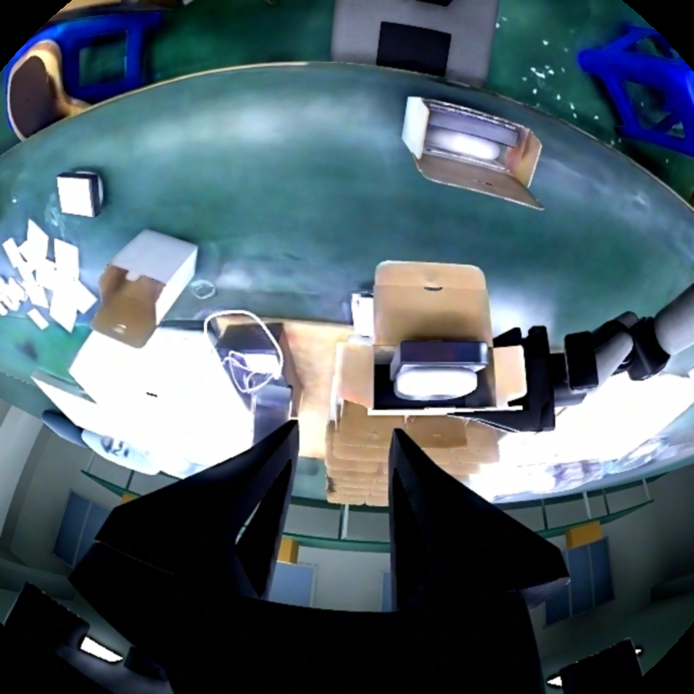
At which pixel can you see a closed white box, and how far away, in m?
(176, 386), 0.442 m

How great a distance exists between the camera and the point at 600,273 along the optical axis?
384mm

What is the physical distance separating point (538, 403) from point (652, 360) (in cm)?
16.7

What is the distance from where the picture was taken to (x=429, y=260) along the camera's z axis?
41.8cm

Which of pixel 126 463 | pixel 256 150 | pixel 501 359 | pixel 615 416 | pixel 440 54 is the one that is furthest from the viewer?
pixel 126 463

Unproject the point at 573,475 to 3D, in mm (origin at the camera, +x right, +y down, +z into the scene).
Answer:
(926, 526, 932)

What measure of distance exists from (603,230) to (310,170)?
443mm

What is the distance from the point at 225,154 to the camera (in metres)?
0.32

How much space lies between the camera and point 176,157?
314mm

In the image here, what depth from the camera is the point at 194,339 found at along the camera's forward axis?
1.653ft

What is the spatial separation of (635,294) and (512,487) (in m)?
0.95

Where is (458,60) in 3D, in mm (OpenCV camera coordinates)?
(317, -818, 554)

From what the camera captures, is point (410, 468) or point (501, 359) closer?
point (410, 468)

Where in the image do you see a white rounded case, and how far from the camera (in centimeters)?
(410, 384), 22.2 centimeters

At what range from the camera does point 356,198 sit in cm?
36.0

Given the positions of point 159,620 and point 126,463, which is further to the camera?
point 126,463

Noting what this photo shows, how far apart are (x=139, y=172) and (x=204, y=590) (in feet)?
1.65

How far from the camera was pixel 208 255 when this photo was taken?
43.4 centimetres

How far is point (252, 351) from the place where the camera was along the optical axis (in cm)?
48.4

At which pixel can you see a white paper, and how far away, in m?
(37,235), 0.378 m

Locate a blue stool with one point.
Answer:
[618,132]
